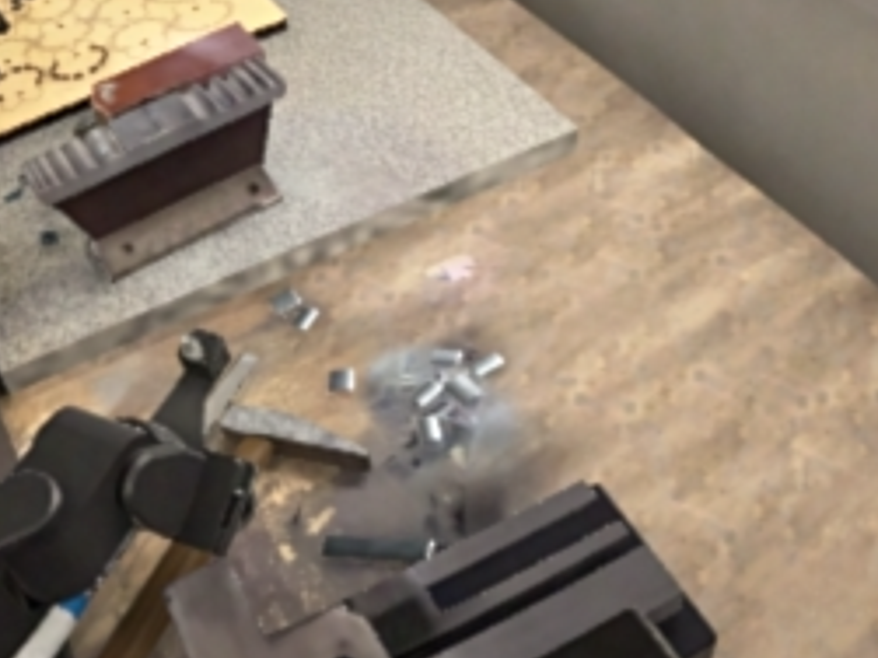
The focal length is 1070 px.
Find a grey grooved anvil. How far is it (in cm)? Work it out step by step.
Pixel: (190, 173)
Opposite edges: (70, 222), (268, 125)
Size in pixels = √((268 − 70)² + (222 − 125)²) = 220 px
True size ≈ 21.0 cm
Depth = focal length × true size ÷ size in pixels = 1070 × 21.0 ÷ 220 = 102.1 cm
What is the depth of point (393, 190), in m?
1.01
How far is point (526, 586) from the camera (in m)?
0.62
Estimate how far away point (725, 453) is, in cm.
76.1
